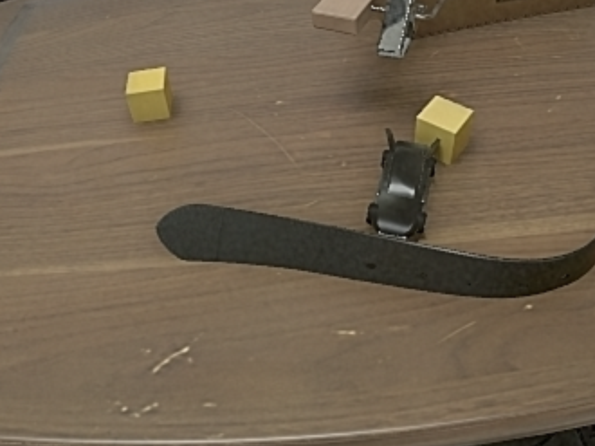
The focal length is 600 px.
How broad is the yellow cube at <146, 102>? I need it in millimetres. Digits only. 30
How far back from the lens is the belt at <260, 230>? I need it in millimetres. Digits only. 306
Find which of the yellow cube at <146, 102> and the black toy car at <397, 192> lies farther from the camera. yellow cube
What is the true 3D distance from the belt at <260, 230> to the black toy car at <397, 192>? I need it in millimetres. Digits only. 76
